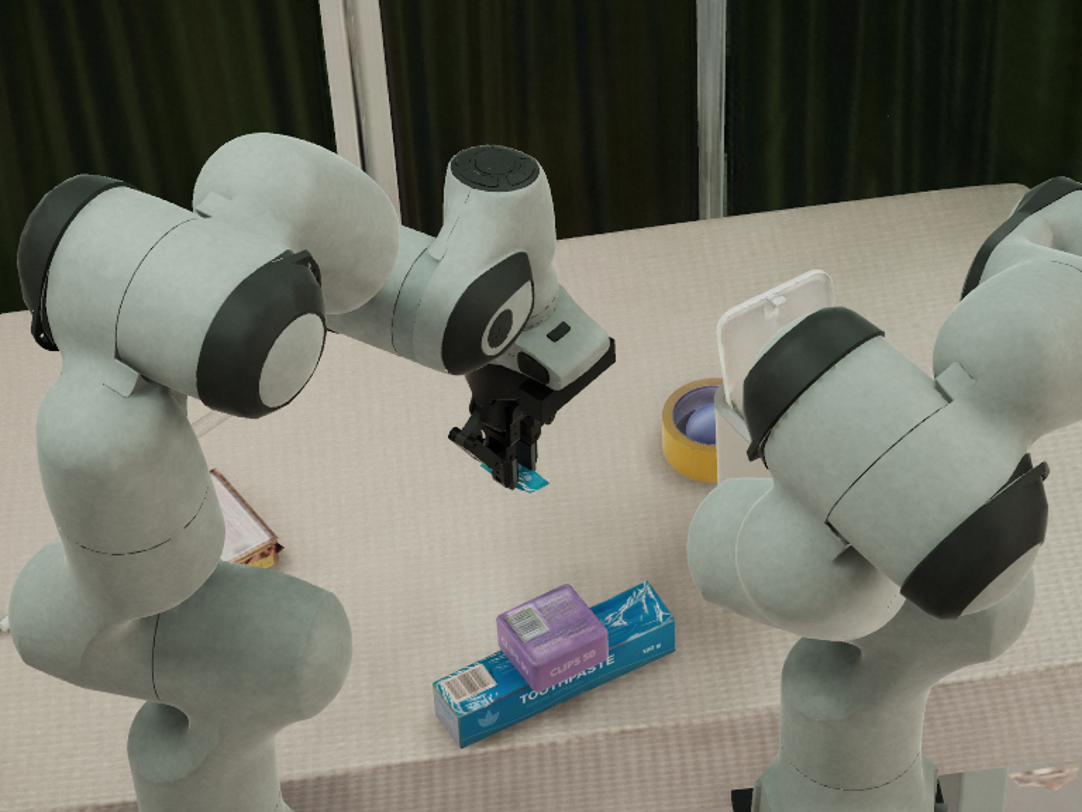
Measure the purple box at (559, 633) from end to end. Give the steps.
True size ≈ 8.1 cm
Edges: (508, 658), (595, 616)
Apparent size = √((595 − 508)² + (658 − 616)²) = 97 px
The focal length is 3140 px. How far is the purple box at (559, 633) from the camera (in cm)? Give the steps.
Distance = focal length × true size ÷ apparent size = 3140 × 8.1 ÷ 97 = 262.2 cm
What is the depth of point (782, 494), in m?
2.020
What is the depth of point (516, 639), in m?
2.612
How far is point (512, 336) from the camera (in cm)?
241.8
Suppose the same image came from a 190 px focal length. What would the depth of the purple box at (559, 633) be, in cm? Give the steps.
Distance = focal length × true size ÷ apparent size = 190 × 8.1 ÷ 97 = 15.9 cm
